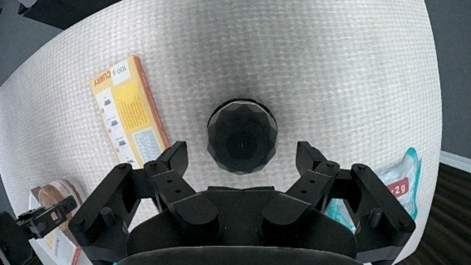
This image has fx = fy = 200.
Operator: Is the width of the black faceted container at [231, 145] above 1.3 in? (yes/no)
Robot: yes
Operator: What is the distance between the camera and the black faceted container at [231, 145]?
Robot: ~6.5 in
